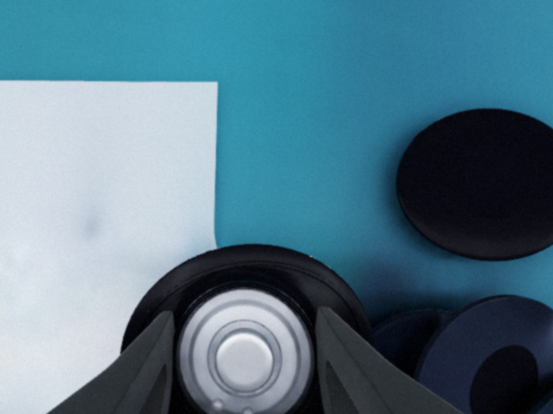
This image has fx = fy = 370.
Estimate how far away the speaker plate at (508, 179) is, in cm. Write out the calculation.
Physical span: about 6.9 cm
Edge pixels: (490, 108), (490, 261)
Span in pixels = 261 - 108 = 153 px
Depth = focal length * physical span / span in pixels = 370 * 6.9 / 153 = 16.7 cm
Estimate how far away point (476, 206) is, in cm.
16.1
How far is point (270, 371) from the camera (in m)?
0.10
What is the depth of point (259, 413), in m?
0.11
